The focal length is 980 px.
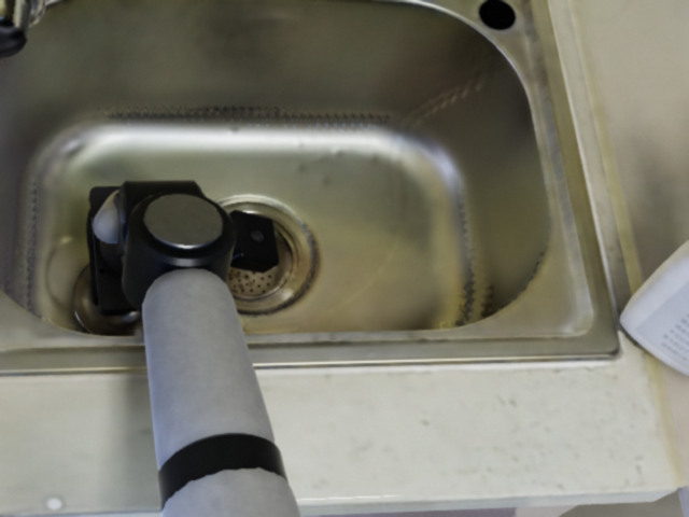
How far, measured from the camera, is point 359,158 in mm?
944

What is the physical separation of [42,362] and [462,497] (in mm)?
281

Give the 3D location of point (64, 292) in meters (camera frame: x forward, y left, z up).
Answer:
(0.841, 0.242, -0.029)

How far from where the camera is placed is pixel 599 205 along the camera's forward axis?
739mm

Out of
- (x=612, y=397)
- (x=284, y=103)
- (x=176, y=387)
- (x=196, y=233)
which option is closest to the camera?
(x=176, y=387)

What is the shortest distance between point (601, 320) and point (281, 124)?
38.0cm

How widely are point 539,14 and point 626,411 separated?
33.8 centimetres

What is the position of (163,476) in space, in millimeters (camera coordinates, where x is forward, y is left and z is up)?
(477, 89, -107)

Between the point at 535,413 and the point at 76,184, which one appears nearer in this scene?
the point at 535,413

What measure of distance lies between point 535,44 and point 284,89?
0.235 meters

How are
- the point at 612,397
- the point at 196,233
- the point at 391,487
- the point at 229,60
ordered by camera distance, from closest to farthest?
the point at 196,233 < the point at 391,487 < the point at 612,397 < the point at 229,60

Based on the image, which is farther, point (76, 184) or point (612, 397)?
point (76, 184)

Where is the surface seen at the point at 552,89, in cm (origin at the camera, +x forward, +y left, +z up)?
(77.5, -16.5, 13.4)

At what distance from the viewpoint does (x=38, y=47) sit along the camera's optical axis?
0.777 meters

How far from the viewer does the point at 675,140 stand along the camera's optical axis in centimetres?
76.8

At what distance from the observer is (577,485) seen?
25.24 inches

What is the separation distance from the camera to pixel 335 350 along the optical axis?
652 millimetres

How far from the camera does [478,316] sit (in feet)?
2.834

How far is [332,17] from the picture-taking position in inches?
32.15

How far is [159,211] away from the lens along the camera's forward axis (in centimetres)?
57.4

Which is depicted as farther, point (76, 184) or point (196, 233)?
point (76, 184)

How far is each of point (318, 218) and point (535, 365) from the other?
1.013ft

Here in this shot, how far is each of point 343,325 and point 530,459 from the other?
267 millimetres
